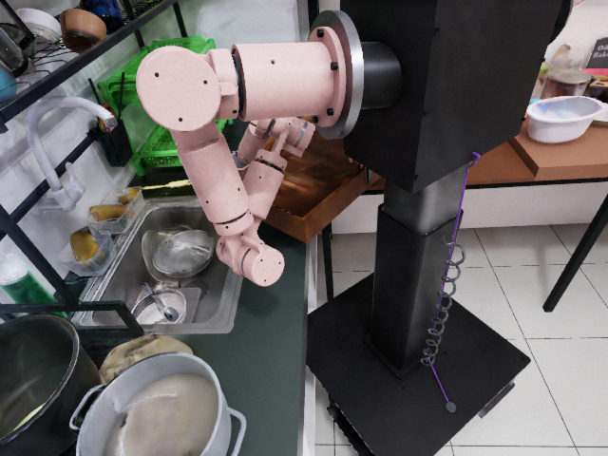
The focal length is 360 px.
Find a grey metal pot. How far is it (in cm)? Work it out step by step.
Pixel: (168, 396)
Endpoints: (79, 403), (227, 403)
Apparent size = 227 − 79 = 148 px
True size ≈ 24.3 cm
Depth = focal length × true size / apparent size = 360 × 24.3 / 148 = 59.1 cm
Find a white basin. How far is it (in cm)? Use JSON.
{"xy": [549, 116], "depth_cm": 122.6}
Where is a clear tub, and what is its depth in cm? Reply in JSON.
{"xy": [102, 259], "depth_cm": 91.6}
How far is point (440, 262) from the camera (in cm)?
85.8
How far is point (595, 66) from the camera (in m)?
1.403
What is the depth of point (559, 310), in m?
1.587
